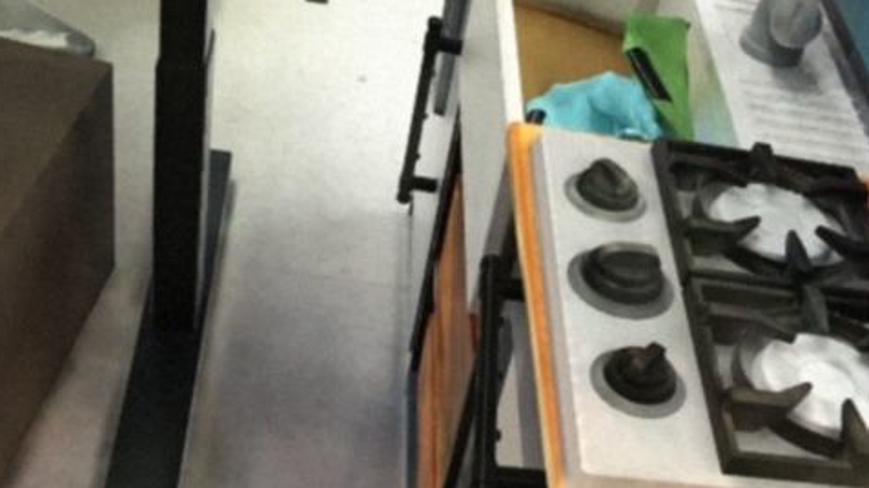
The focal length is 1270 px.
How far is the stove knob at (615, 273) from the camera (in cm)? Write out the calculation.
Real size ≈ 4.5 cm
Endpoints: (582, 273), (662, 273)
Size in the image = 662 − 582 = 80 px
Depth = focal length × real size / size in the image = 1270 × 4.5 / 80 = 71.4 cm
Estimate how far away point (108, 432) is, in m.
1.297
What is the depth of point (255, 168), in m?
1.672
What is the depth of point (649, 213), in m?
0.756
